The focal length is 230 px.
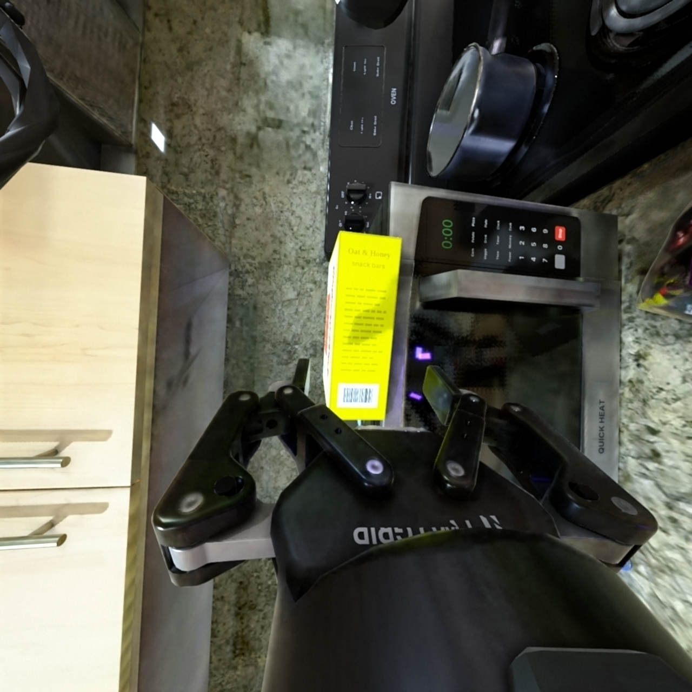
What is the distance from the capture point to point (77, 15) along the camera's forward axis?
18.41 inches

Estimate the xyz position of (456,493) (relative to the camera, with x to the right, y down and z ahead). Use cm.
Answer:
(3.2, 4.3, 6.8)

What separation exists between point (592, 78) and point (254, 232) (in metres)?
0.625

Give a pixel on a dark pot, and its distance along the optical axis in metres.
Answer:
(489, 129), 0.330 metres

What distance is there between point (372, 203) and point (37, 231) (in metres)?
0.549

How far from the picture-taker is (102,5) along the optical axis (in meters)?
0.507

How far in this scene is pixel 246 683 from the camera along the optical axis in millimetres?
605

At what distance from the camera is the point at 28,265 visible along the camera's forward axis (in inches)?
11.44

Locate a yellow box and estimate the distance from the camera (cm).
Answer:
(356, 398), 20.1 cm

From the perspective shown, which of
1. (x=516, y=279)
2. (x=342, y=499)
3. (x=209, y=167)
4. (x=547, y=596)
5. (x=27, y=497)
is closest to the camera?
(x=547, y=596)

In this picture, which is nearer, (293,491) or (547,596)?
(547,596)

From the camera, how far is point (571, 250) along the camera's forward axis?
250 mm

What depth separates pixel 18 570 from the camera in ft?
0.942

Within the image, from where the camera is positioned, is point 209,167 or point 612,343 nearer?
point 612,343

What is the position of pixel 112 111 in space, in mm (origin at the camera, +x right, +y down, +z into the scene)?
(-528, -531, 531)

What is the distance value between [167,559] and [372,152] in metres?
0.713

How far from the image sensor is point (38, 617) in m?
0.289

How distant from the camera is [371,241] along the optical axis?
184 millimetres

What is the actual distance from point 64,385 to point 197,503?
0.393 metres
